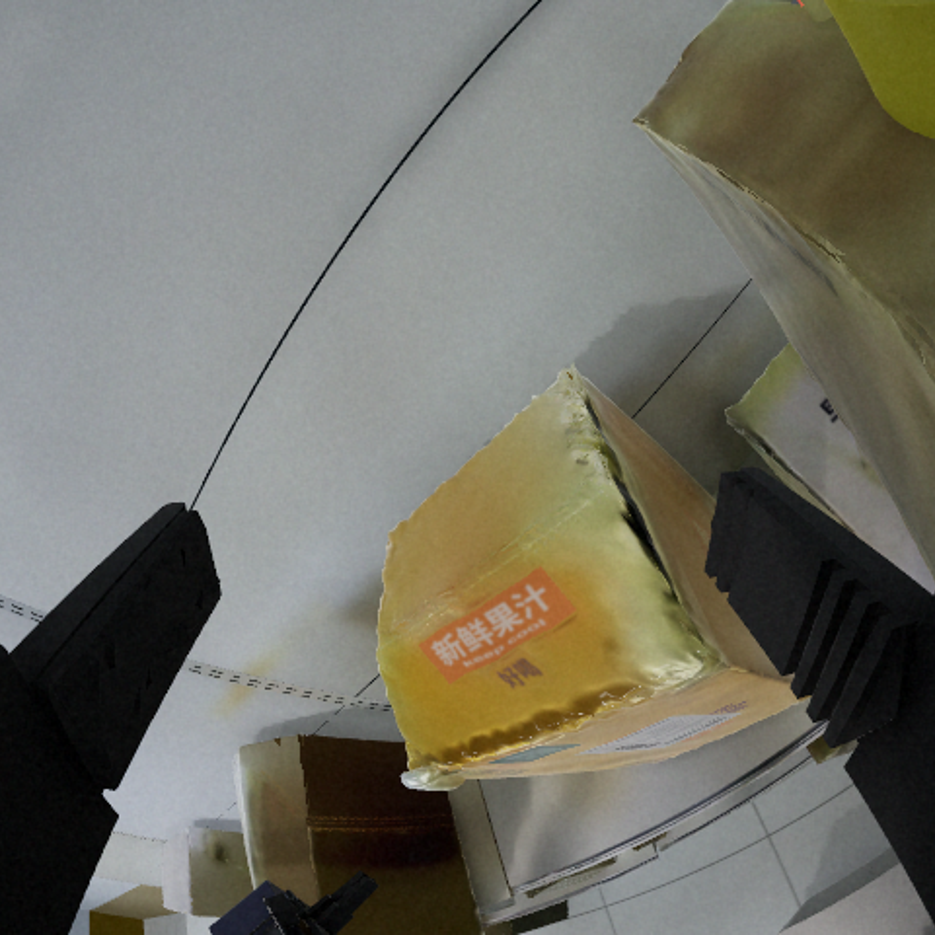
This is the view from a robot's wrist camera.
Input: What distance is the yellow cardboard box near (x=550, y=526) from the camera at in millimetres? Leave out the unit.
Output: 262
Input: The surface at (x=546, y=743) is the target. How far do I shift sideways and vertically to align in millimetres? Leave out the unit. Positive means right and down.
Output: (52, 192)
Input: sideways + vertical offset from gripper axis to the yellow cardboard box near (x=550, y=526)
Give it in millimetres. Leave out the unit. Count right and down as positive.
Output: (52, 89)
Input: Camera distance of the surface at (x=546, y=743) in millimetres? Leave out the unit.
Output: 248
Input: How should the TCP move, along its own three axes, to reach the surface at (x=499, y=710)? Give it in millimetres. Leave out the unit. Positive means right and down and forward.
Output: (28, 180, 132)
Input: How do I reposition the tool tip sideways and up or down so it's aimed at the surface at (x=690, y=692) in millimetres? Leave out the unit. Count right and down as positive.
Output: (119, 149)
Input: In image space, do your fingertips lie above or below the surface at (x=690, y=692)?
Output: above
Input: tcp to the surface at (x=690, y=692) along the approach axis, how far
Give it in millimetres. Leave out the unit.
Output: 103
